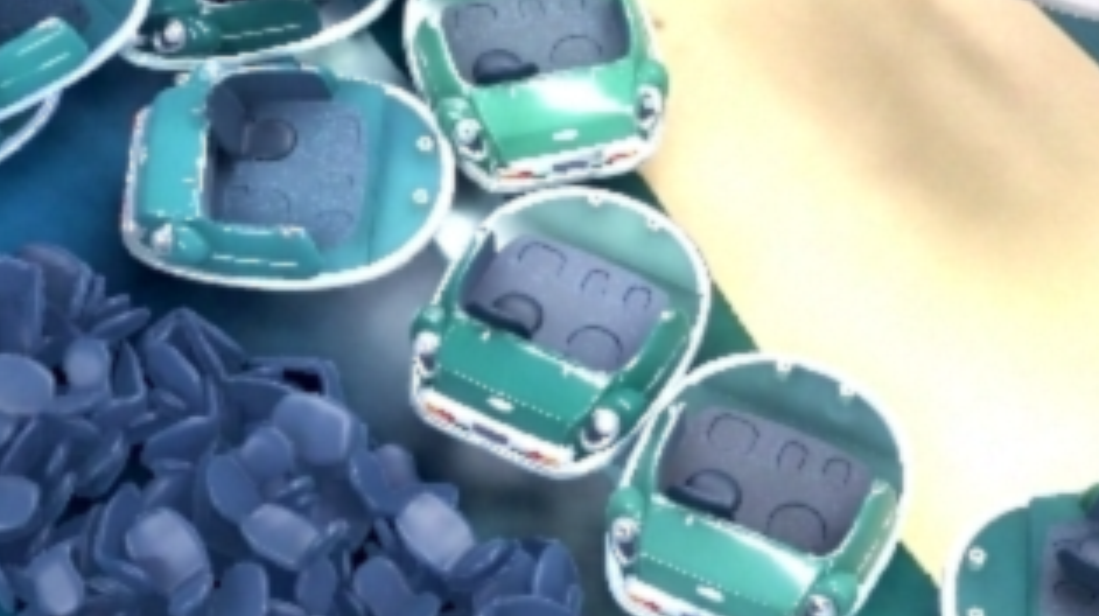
Can I get the width of the green shell seen at (365, 162)? [metres] Tell me briefly. -> Measured across, the green shell seen at (365, 162) comes to 0.19 meters.
please estimate depth for the green shell seen at (365, 162)
[metres] Tell me briefly. -> From the lens, the green shell seen at (365, 162) is about 2.12 meters away.
